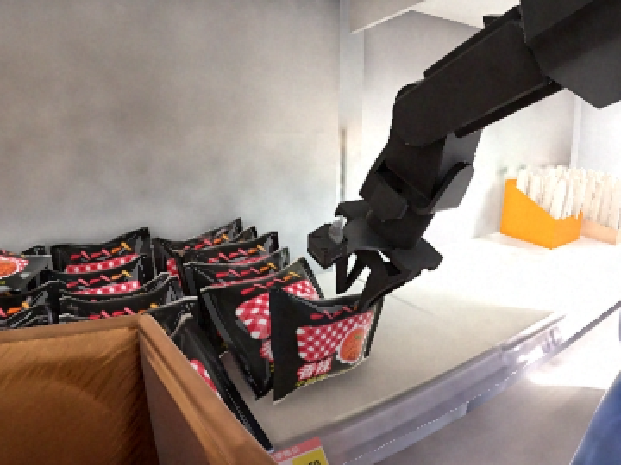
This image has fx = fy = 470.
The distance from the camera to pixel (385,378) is 51.1 cm.
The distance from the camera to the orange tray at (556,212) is 97.6 cm.
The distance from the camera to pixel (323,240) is 37.9 cm.
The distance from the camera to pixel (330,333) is 46.0 cm.
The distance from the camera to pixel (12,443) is 19.7 cm.
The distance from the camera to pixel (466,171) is 38.4 cm.
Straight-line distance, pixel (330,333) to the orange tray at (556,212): 76.3 cm.
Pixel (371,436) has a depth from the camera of 44.2 cm.
